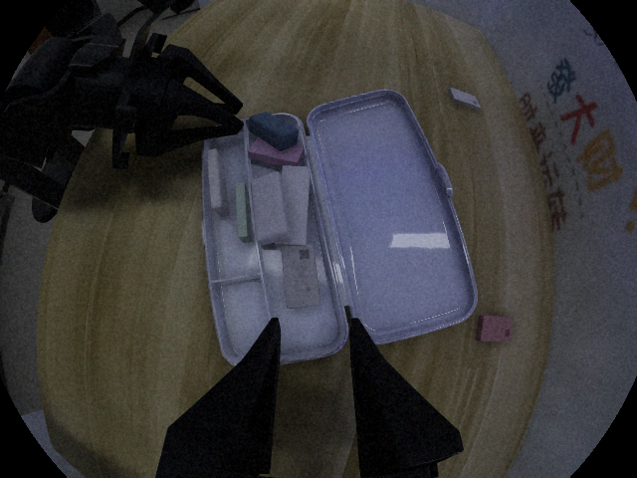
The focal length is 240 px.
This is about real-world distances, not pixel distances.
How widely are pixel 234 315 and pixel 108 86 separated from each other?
0.18m

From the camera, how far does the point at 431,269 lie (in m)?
0.16

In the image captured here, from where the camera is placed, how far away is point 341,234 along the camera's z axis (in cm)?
17.7

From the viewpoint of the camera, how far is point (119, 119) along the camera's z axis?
0.09m

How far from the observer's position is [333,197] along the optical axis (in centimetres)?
18.5

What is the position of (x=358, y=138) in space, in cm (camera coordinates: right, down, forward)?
(3.5, -8.6, 19.2)

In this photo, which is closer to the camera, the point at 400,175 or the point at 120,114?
the point at 120,114

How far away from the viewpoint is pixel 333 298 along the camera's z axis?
0.17 metres

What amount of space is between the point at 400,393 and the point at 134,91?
19.2 cm

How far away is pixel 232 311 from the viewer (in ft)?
0.53

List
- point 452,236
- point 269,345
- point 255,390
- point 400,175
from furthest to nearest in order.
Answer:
point 400,175
point 452,236
point 269,345
point 255,390

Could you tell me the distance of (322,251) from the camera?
0.17m

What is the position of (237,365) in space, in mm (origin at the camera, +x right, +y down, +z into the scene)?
(-29, 45, 74)

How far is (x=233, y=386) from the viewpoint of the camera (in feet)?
0.21

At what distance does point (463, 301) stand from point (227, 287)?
0.17 metres

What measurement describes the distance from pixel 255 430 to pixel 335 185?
17.3 cm

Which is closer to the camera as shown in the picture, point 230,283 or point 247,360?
point 247,360

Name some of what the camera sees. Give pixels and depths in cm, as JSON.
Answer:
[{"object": "pale green eraser", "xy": [244, 215], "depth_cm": 16.3}, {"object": "blue eraser", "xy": [259, 123], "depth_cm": 17.4}, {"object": "pink eraser", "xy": [276, 157], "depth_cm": 17.7}, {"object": "white eraser", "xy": [302, 277], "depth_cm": 16.2}]
